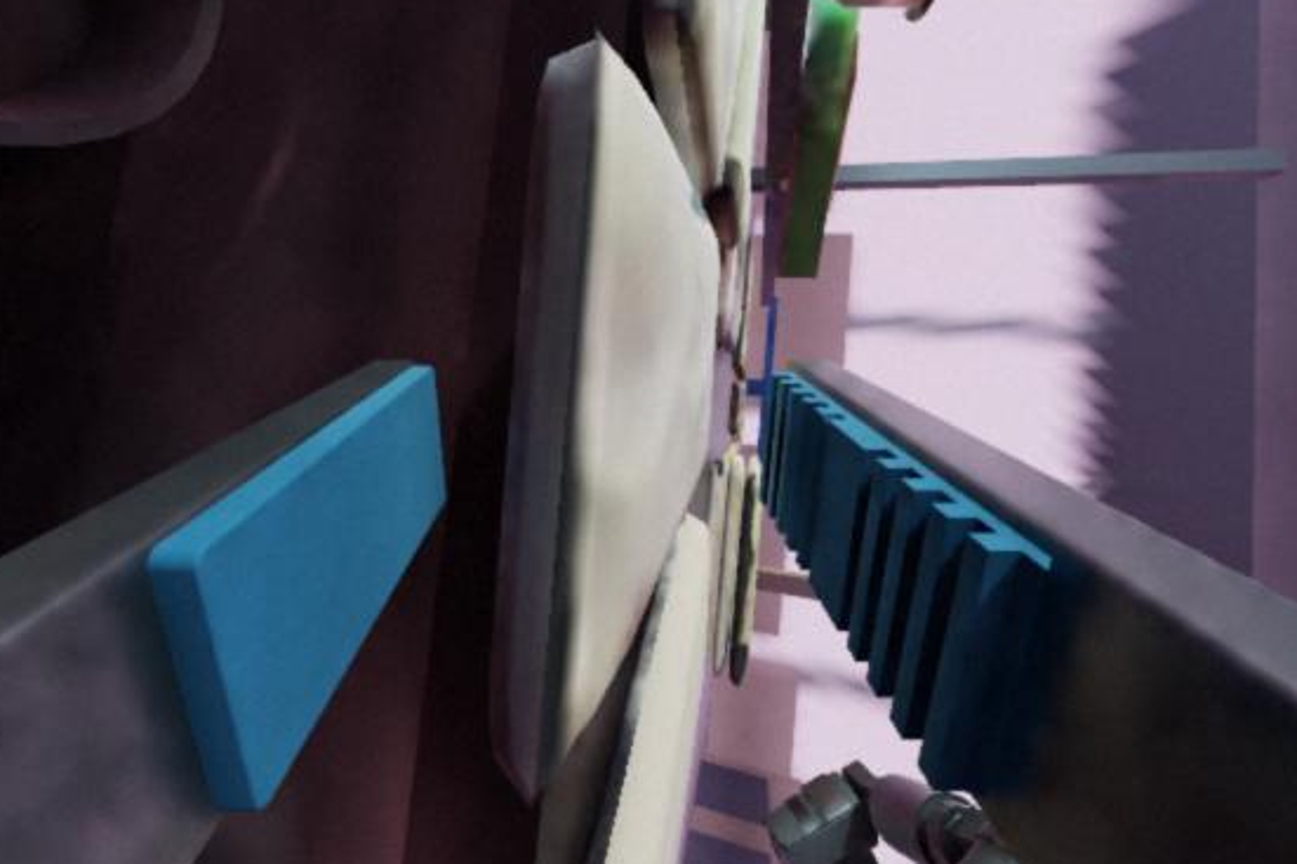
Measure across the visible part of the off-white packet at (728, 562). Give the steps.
Real size ≈ 17.9 cm
Edge pixels: (719, 675), (737, 454)
Size in the image = √((737 − 719)² + (675 − 454)²) = 222 px
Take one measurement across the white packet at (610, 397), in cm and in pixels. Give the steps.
Real size ≈ 9.1 cm
Edge pixels: (584, 732), (636, 77)
Size in the image = √((636 − 584)² + (732 − 77)²) = 657 px
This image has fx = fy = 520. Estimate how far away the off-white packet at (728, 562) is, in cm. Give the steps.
Depth = focal length × real size ÷ size in the image = 520 × 17.9 ÷ 222 = 41.9 cm
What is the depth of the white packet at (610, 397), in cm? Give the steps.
Depth = focal length × real size ÷ size in the image = 520 × 9.1 ÷ 657 = 7.2 cm
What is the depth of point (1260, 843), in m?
0.022
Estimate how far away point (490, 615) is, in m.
0.113
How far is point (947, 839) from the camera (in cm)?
39.1
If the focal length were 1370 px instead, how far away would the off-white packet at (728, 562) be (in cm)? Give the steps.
Depth = focal length × real size ÷ size in the image = 1370 × 17.9 ÷ 222 = 110.5 cm
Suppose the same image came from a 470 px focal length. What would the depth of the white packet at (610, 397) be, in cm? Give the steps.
Depth = focal length × real size ÷ size in the image = 470 × 9.1 ÷ 657 = 6.5 cm
